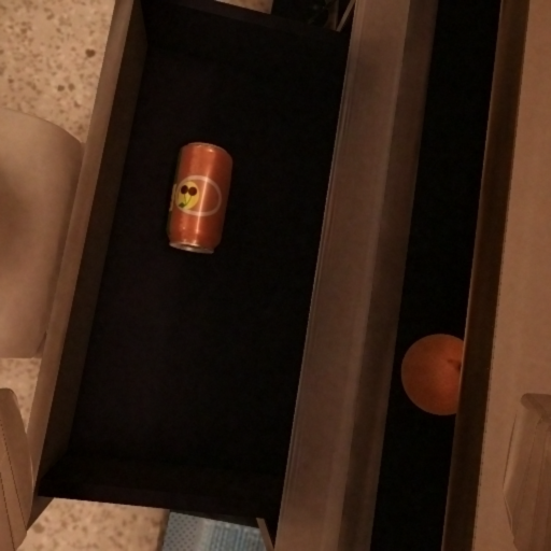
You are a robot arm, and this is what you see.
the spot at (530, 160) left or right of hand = right
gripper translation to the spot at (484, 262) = right by 0.068 metres, then up by 0.022 metres, then forward by 0.066 metres
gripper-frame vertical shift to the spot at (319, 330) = down by 0.074 metres
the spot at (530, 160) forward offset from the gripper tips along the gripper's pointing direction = 0.070 metres
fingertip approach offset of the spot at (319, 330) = 0.254 metres
